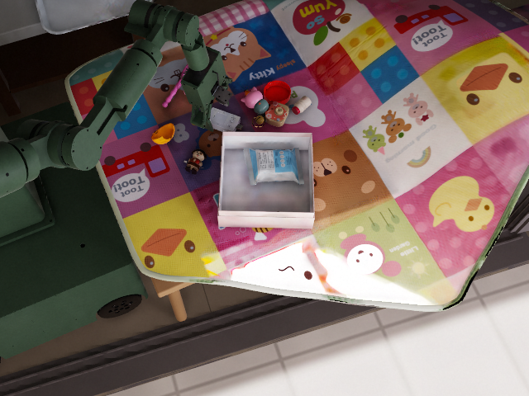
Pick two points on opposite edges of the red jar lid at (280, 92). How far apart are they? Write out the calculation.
Physical size ≈ 6.4 cm
Edge pixels: (263, 92), (290, 92)
Size in pixels = 290 - 263 = 27 px
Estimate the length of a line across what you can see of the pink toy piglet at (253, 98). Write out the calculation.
Physical size ≈ 7.2 cm
Edge pixels: (244, 90), (266, 110)
Size in pixels = √((266 - 244)² + (110 - 90)²) = 30 px
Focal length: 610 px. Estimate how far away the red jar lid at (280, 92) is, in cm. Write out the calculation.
Depth = focal length · physical size / size in pixels = 610 · 6.4 / 27 = 144.6 cm
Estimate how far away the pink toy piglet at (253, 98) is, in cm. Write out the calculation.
Depth = focal length · physical size / size in pixels = 610 · 7.2 / 30 = 146.4 cm
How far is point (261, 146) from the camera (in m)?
1.374
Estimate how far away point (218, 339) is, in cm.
168.6
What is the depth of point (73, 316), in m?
1.588
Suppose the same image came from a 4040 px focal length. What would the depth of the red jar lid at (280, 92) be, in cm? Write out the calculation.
Depth = focal length · physical size / size in pixels = 4040 · 6.4 / 27 = 957.6 cm
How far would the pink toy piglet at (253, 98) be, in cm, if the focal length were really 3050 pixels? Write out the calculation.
Depth = focal length · physical size / size in pixels = 3050 · 7.2 / 30 = 732.0 cm
